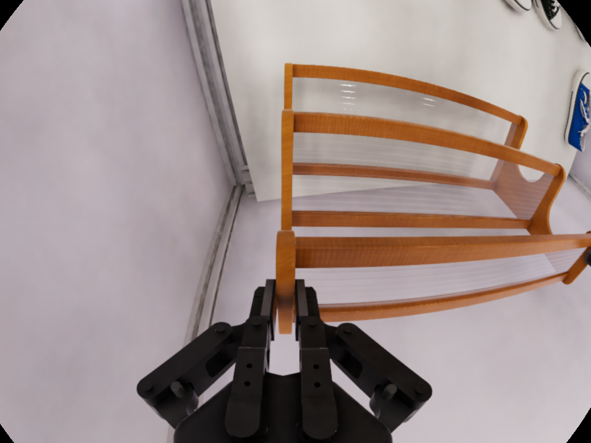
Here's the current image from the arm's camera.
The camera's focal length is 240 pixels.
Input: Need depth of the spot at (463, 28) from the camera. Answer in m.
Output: Depth: 0.278m.
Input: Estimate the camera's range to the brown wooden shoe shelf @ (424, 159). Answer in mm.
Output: 252mm from the camera.
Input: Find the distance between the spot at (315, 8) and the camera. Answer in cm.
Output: About 29.1cm.
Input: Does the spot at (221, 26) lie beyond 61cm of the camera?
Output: no
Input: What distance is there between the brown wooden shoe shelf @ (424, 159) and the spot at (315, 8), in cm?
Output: 30.6cm
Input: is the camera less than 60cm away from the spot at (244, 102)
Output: yes
